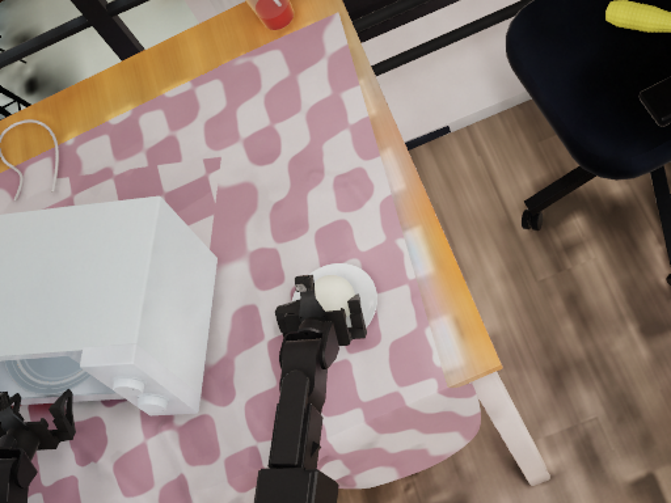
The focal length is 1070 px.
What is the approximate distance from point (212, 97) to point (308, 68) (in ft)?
0.685

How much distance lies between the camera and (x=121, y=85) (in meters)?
2.282

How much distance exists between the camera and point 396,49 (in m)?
3.019

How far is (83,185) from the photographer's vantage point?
85.92 inches

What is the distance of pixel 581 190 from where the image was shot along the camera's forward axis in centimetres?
267.6

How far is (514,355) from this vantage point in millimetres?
2532

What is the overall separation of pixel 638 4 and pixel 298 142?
761 mm

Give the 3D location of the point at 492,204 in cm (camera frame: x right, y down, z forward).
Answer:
(40.2, -11.9, 273.9)

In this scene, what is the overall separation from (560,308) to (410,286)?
2.715ft

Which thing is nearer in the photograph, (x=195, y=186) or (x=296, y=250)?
(x=296, y=250)

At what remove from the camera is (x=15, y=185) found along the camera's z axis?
7.362 ft

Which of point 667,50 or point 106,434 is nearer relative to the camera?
point 106,434

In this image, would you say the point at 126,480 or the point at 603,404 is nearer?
the point at 126,480

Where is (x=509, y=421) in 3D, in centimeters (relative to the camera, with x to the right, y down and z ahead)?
(32.7, 32.0, 201.2)

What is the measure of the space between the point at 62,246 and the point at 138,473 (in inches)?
16.15

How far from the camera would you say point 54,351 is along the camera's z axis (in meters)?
1.691

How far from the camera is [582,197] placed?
104.98 inches
